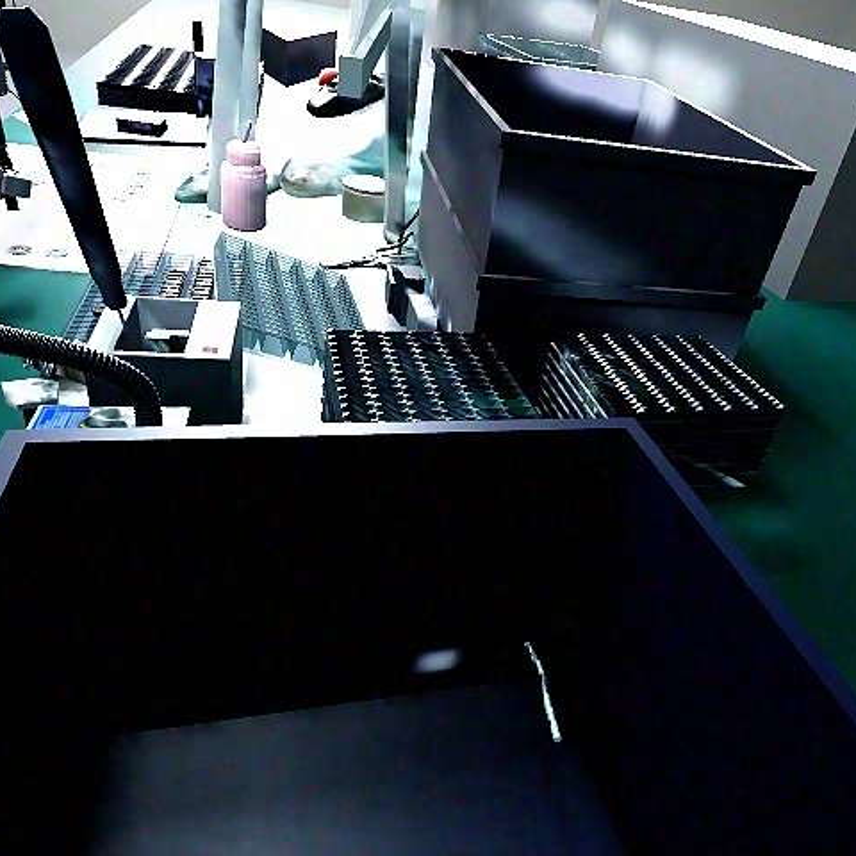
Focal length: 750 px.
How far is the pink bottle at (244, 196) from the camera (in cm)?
126.2
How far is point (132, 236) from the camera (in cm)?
124.7
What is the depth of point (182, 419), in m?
0.709
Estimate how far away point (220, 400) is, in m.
0.750
